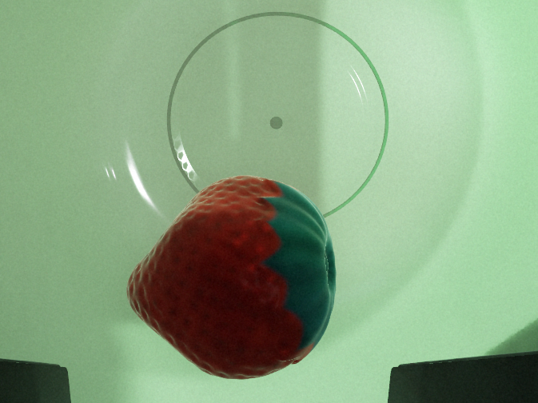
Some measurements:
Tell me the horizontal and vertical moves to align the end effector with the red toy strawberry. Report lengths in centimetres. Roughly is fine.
right: 1; up: 2
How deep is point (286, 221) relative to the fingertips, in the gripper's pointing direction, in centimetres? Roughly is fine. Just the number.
2
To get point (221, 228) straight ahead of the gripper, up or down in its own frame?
up
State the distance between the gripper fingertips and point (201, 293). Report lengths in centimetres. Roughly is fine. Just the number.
2
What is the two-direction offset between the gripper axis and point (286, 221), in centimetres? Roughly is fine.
right: 1; up: 2
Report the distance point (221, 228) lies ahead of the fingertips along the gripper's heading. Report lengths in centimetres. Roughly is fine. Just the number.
2
